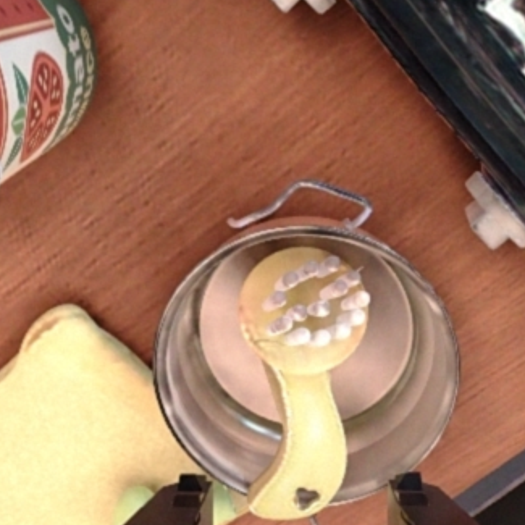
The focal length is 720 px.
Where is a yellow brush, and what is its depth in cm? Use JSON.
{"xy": [314, 286], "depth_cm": 23.1}
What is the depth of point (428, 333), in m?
0.25
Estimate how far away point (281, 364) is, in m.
0.22
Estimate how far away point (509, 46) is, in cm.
18.1
